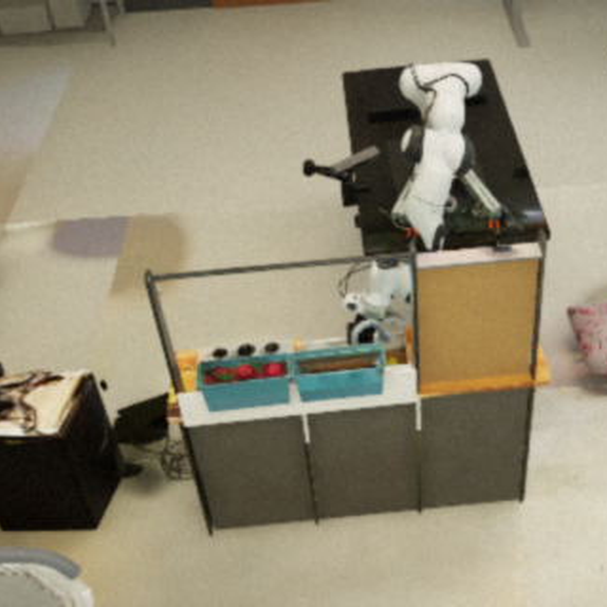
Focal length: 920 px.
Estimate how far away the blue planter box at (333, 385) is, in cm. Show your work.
Real size ≈ 23.8 cm
Edge pixels: (298, 389), (382, 380)
Size in pixels = √((382 - 298)² + (389 - 380)²) = 84 px
Depth = focal length × real size / size in pixels = 920 × 23.8 / 84 = 260.7 cm
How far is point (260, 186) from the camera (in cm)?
455.6
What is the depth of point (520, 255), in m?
2.387
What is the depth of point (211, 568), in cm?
293.7
